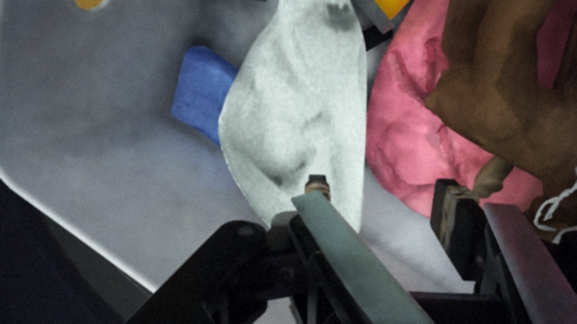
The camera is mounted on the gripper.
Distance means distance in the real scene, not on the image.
<question>From pixel (x=389, y=129), how far is pixel (x=297, y=52)? Answer in a sentence.</question>
<answer>The Euclidean distance from pixel (x=389, y=129) to pixel (x=297, y=52) measures 81 millimetres.</answer>
<question>What margin of depth does pixel (x=297, y=52) have over pixel (x=289, y=288)? Answer in a sentence.</question>
<answer>The depth of pixel (x=297, y=52) minus the depth of pixel (x=289, y=288) comes out to 136 millimetres.</answer>
<question>Could you estimate how far pixel (x=187, y=234) is from the camera? Answer in a sentence.</question>
<answer>The distance between the lens and pixel (x=187, y=234) is 248 millimetres.</answer>
<question>Distance, pixel (x=289, y=288) to pixel (x=291, y=38)? Answer in a sentence.</question>
<answer>Between pixel (x=289, y=288) and pixel (x=291, y=38), the distance is 176 millimetres.</answer>
<question>How far apart, point to point, are pixel (x=288, y=94) and pixel (x=462, y=252)? Answer in a sentence.</question>
<answer>Measured in 3D, the distance from pixel (x=288, y=94) to pixel (x=462, y=252) is 168 millimetres.</answer>
